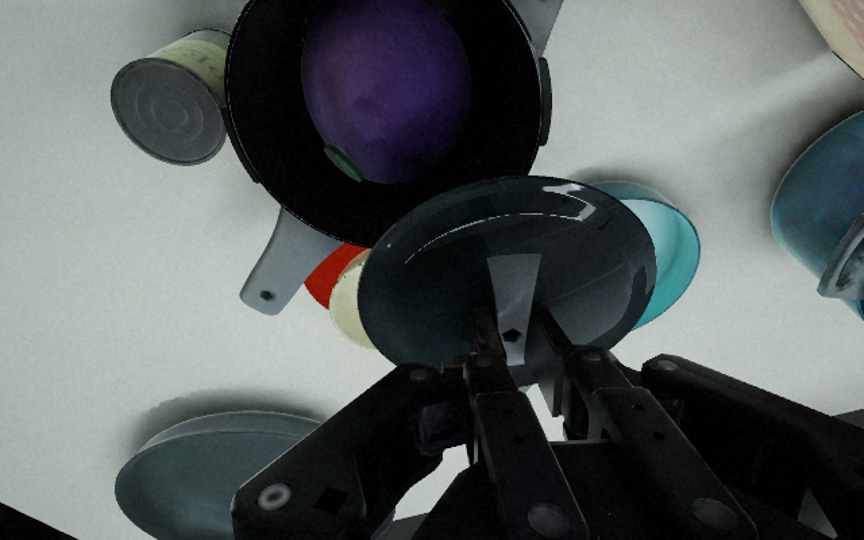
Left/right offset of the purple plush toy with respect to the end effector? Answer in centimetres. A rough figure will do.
Left by 4 cm.
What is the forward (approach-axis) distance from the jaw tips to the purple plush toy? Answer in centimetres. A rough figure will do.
3 cm.
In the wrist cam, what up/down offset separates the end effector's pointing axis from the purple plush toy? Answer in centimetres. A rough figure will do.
Up by 8 cm.
